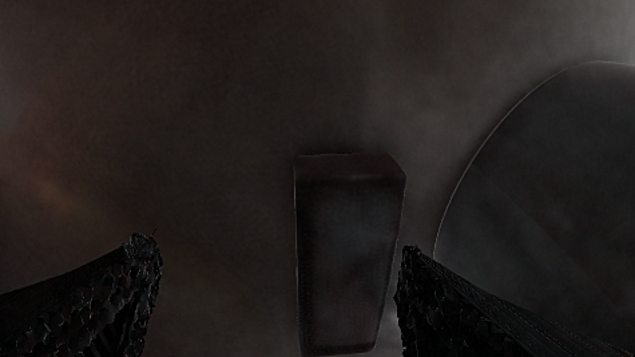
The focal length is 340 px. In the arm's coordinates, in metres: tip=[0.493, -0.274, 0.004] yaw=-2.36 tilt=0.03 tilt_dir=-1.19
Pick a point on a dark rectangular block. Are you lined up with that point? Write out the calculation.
Dark rectangular block: pixel (342, 193)
Where the gripper would land: (281, 146)
Offset right in the picture: about 0.030 m
Offset up in the picture: about -0.010 m
Picture right, in the arm's axes = (cos(yaw), sin(yaw)) = (cos(-2.36), sin(-2.36)) = (-0.710, -0.704)
Picture up, in the arm's axes = (-sin(yaw), cos(yaw)) = (0.704, -0.710)
Move = offset right * picture right + offset up * picture up = 0.030 * (-0.710, -0.704) + (-0.010) * (0.704, -0.710) = (-0.028, -0.014) m
New position = tip + move = (0.493, -0.274) + (-0.028, -0.014) = (0.465, -0.288) m
Length of the move = sqrt((-0.028)^2 + (-0.014)^2) = 0.031 m
Lined up (within 0.02 m)? 0.031 >= 0.02, so no
